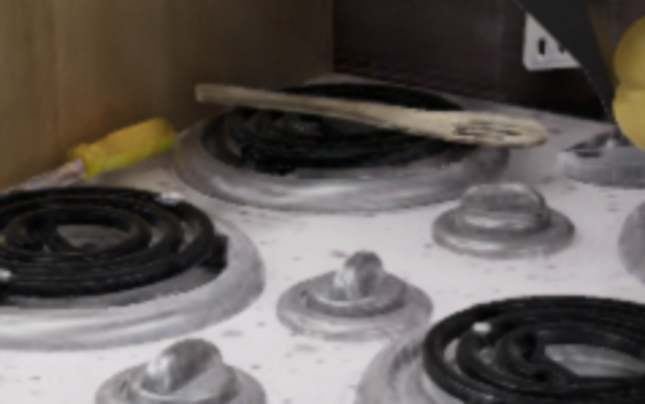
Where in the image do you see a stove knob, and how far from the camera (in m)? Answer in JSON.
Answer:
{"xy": [353, 288], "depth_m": 0.822}

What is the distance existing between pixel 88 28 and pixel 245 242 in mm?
143

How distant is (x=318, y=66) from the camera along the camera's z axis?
1112 millimetres

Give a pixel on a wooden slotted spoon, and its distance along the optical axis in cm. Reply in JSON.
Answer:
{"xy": [440, 123], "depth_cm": 97.3}

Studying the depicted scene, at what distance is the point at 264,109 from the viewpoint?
1.003 m

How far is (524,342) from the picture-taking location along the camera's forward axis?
77.0 cm

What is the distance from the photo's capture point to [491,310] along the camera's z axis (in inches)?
31.18

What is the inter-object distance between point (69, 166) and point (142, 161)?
4.1cm

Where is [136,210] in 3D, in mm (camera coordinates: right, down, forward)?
(-68, 3, 890)

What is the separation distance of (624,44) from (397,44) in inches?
13.09

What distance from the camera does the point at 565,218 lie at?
91.2 cm

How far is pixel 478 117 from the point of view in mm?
978

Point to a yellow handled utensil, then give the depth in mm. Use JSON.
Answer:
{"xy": [161, 139], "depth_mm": 995}

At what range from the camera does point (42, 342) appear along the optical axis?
806 mm

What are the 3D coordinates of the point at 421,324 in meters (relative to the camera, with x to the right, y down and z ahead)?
(0.033, 0.041, 0.823)

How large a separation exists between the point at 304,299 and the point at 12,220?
0.115 meters

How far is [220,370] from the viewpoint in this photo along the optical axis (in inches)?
30.11
